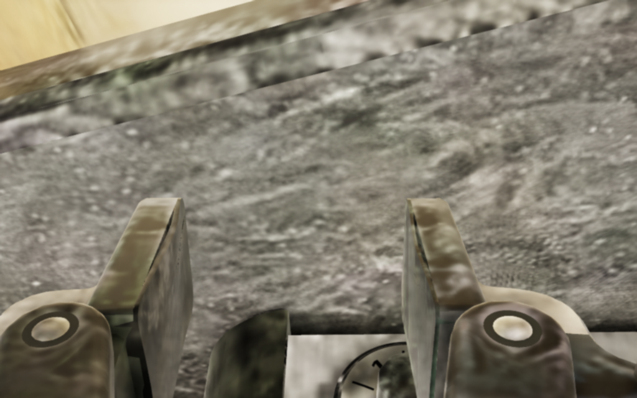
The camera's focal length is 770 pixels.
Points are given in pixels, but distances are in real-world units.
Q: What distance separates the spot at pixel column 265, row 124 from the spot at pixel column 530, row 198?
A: 9.2 centimeters
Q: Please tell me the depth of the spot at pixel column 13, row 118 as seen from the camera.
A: 24.4 centimeters
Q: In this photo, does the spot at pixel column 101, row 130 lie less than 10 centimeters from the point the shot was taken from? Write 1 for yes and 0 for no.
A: 0
